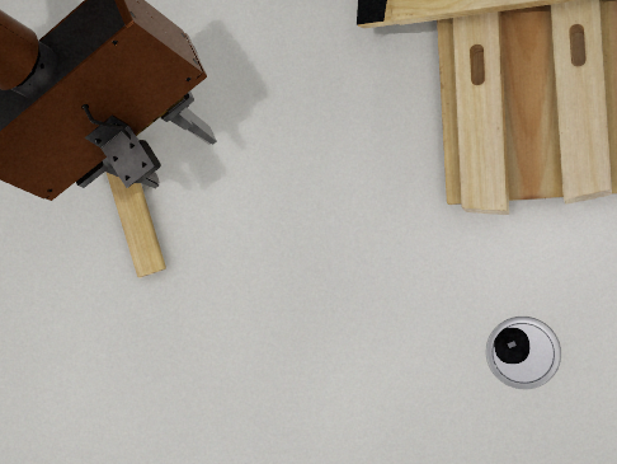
### How far from the camera would you say the wooden crossbar seen at 147,251 is? Give it in centimeters. Leave out the unit.
83.9

### How far is the point at 56,164 from me, looking through this camera? Give it in centimeters. Leave out the unit.
66.4

### Order the point at 232,406 and the wooden leg seen at 489,117 by distance to the camera: which is closest?
wooden leg seen at 489,117

### Tell me the distance between the camera and the point at 568,403. Give it in centimeters. Leave out the unit.
74.1

### Give me the depth of the point at 598,356. Give it in centimeters. Leave out the unit.
73.4

### Which of the point at 497,66 and the point at 154,254 is at the greater distance from the camera?
point at 154,254

### what is distance of the point at 381,455 to the camera
Give it in centimeters. Leave out the unit.
78.8

### how far away is the wooden crossbar seen at 147,251 from the point at 56,164
Give it in centimeters. Leave out the unit.
19.0

